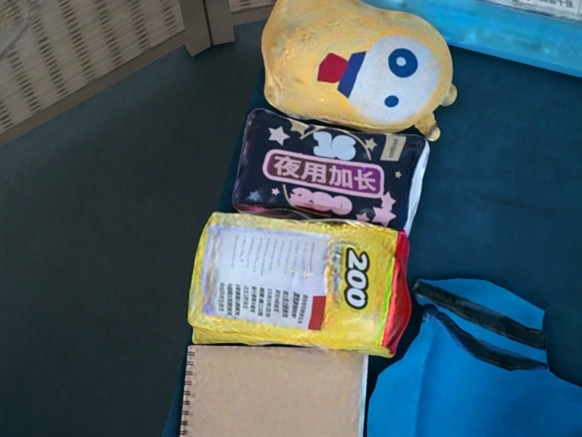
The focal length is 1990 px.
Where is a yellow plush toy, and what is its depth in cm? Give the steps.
Pixel: (347, 70)
Endpoints: (261, 46), (453, 84)
Span in pixels = sqrt((453 - 261)**2 + (84 - 46)**2) = 196 px
Actual span ~ 16.6 cm
Depth = focal length * actual span / span in pixels = 1990 * 16.6 / 196 = 168.5 cm
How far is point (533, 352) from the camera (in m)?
1.643
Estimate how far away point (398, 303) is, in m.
1.605
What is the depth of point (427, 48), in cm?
165.5
